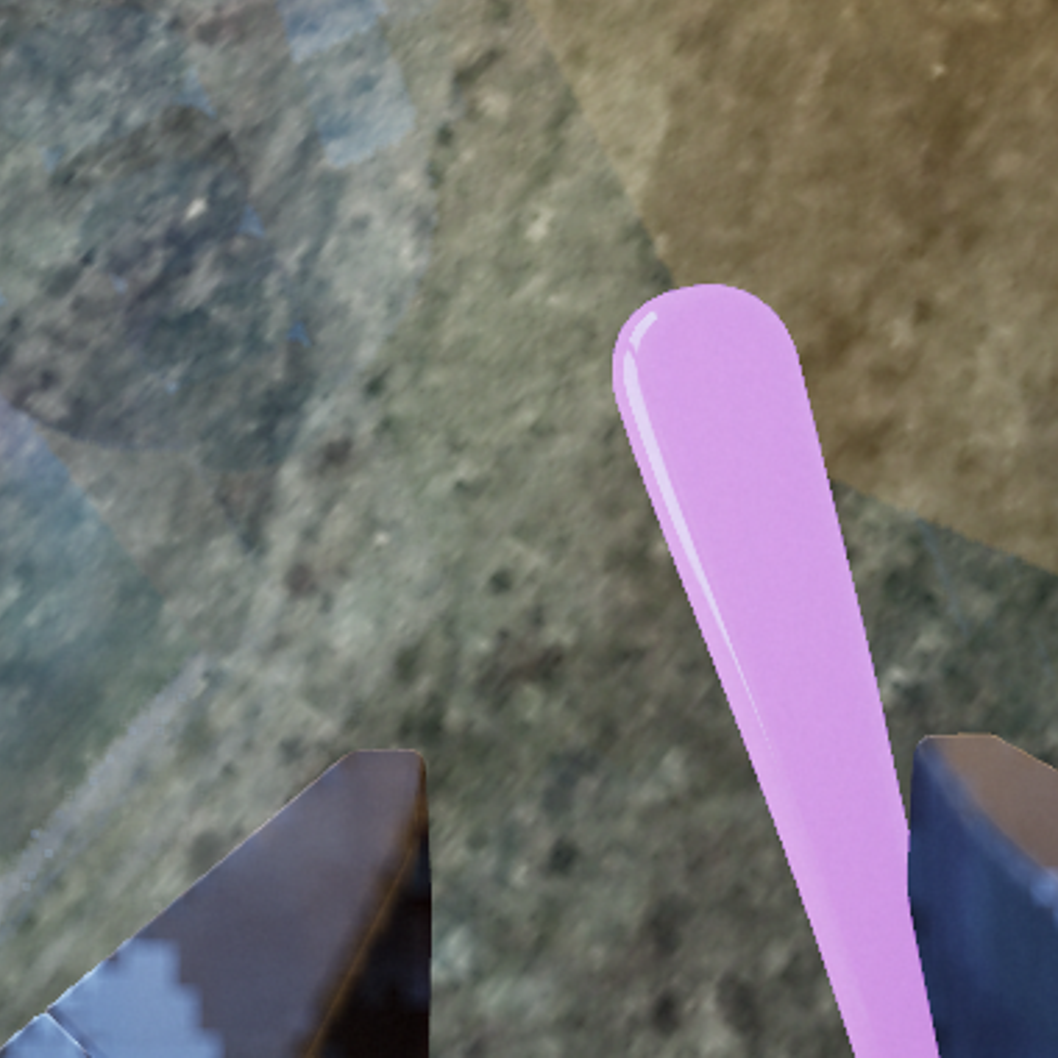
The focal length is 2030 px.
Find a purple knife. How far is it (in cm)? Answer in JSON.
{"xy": [705, 480], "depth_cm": 24.0}
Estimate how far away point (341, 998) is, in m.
0.080
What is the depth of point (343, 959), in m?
0.081
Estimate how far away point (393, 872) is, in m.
0.091
